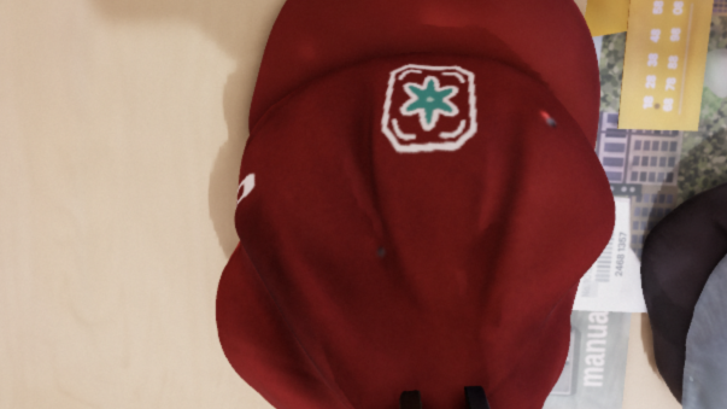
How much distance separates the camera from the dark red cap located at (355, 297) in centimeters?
18.0
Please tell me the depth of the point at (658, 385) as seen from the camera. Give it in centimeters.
31.8
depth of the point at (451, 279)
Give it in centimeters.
17.3
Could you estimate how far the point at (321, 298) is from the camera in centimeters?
17.0
